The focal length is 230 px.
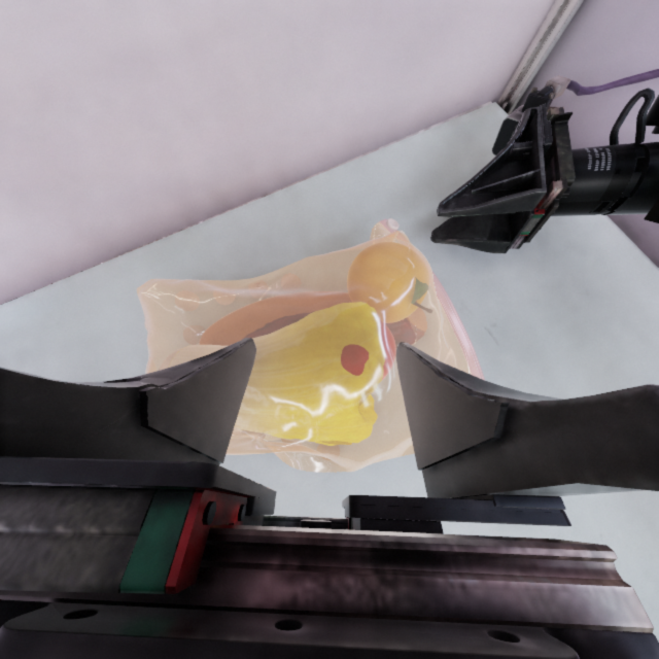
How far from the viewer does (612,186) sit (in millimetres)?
203

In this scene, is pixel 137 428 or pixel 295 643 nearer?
pixel 295 643

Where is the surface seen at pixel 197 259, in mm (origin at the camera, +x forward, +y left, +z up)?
(312, 177, 93)

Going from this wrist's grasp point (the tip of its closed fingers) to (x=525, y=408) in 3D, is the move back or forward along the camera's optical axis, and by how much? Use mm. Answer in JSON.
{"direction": "back", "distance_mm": 90}

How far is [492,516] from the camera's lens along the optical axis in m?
0.063

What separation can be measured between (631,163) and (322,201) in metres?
0.300

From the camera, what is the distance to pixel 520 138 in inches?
9.08

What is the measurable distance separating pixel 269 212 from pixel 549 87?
33.4 cm

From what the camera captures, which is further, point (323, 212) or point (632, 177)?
point (323, 212)

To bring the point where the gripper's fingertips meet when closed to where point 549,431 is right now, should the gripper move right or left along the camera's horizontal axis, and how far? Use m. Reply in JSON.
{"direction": "right", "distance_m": 0.047}

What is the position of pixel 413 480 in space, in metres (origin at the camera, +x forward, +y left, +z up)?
(0.244, -0.088, -0.158)

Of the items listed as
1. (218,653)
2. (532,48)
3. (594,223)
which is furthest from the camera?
(532,48)

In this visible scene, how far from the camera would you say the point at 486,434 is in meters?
0.064

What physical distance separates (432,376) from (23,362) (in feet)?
1.469

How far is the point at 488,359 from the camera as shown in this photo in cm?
27.5

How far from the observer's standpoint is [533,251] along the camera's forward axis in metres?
0.311

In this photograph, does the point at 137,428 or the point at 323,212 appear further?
the point at 323,212

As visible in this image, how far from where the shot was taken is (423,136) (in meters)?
0.363

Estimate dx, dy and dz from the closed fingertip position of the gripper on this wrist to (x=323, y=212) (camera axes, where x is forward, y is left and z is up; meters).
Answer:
(0.186, 0.006, 0.170)

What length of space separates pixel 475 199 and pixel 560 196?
0.064m

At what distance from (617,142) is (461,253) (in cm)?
14.6

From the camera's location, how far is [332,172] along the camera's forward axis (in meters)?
0.347

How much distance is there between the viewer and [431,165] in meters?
0.349

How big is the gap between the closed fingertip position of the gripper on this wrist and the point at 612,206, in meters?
0.304

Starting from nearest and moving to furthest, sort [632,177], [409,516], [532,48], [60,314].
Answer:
[409,516] → [632,177] → [60,314] → [532,48]

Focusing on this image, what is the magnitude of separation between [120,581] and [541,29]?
0.624 m

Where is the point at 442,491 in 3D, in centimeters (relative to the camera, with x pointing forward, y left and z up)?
(9.3, -4.5, -6.4)
